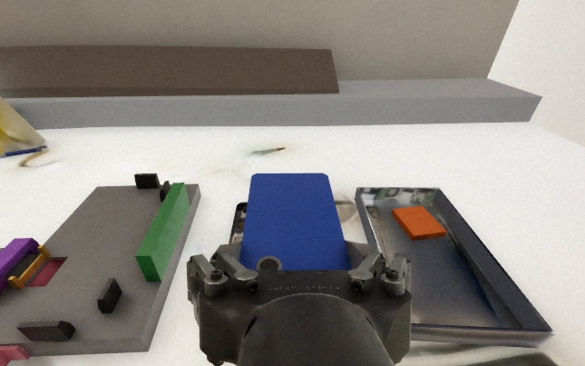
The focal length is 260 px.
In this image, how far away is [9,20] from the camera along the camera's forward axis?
52.9 cm

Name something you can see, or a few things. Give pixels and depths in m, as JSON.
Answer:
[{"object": "jig", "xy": [99, 281], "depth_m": 0.209}, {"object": "orange block", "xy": [419, 217], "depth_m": 0.304}, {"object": "bottle", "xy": [12, 128], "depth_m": 0.414}]

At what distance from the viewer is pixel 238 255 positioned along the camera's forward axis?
0.192m

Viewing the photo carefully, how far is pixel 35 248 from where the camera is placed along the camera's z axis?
22.4 centimetres

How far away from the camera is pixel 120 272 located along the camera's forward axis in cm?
21.7

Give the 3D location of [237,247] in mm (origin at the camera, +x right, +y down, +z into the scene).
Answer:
(-41, 47, 188)

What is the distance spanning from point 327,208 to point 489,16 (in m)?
0.670

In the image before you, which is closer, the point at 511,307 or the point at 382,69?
the point at 511,307

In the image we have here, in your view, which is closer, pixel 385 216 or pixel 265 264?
pixel 265 264

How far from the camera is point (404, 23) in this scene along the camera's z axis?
60.6cm

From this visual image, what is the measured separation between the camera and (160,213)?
23.3cm

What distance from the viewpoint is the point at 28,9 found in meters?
0.523

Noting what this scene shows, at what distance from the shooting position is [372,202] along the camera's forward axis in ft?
1.109

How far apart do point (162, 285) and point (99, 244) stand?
0.282ft

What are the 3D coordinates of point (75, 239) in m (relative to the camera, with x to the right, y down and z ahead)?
(-0.213, 0.056, 0.246)

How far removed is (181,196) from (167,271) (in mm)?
76

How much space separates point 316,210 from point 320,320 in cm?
17.3

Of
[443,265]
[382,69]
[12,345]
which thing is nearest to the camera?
[12,345]
